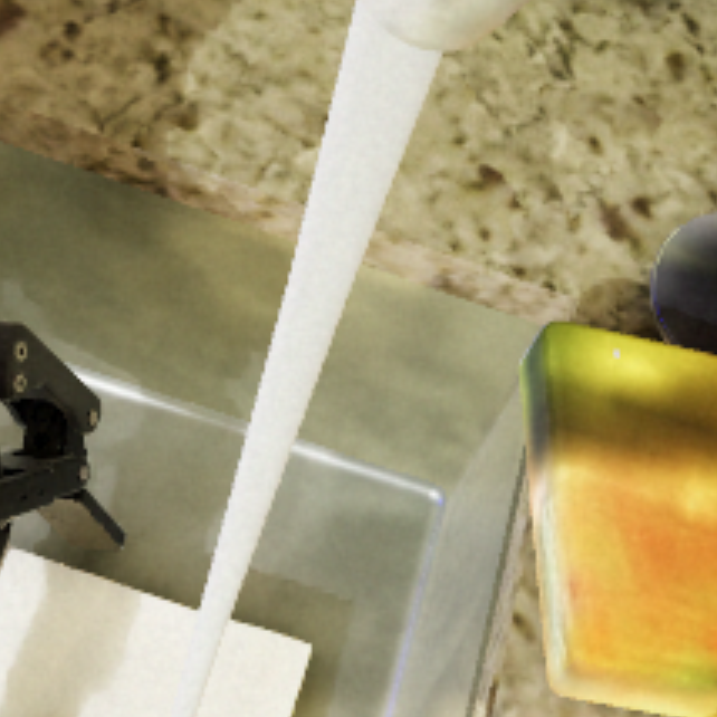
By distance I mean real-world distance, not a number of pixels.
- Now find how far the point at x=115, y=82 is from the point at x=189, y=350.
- approximately 11.6 cm
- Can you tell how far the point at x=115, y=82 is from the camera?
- approximately 44.6 cm
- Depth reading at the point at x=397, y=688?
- approximately 52.4 cm
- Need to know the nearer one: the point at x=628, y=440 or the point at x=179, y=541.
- the point at x=628, y=440
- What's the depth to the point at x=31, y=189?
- approximately 47.0 cm
